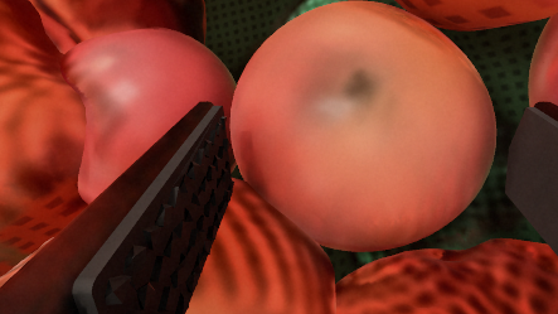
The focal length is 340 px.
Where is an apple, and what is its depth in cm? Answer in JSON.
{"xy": [340, 154], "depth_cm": 8.0}
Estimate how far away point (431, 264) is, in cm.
10.5
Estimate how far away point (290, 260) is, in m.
0.08
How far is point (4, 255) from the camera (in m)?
0.11
